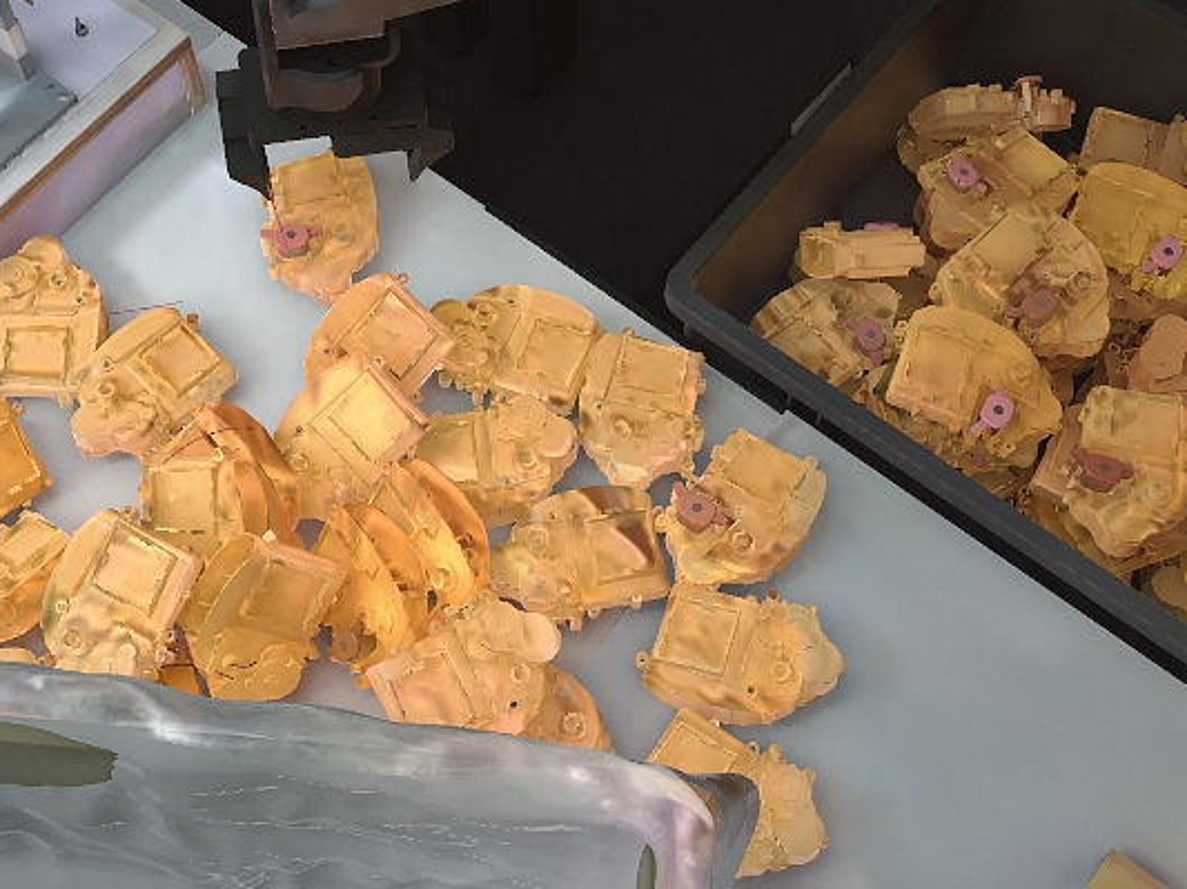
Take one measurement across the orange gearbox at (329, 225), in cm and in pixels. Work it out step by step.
Real span ≈ 7.7 cm
Edge pixels: (263, 229), (378, 223)
Span in the image = sqrt((378 - 263)^2 + (229 - 223)^2) = 115 px
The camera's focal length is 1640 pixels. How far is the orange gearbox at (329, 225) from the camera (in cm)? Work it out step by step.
Depth = focal length * real span / span in the image = 1640 * 7.7 / 115 = 109.8 cm
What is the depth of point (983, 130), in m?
1.204
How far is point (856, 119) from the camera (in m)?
1.121
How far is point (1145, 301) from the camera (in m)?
1.089
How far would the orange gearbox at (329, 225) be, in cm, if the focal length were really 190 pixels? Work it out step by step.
Depth = focal length * real span / span in the image = 190 * 7.7 / 115 = 12.7 cm
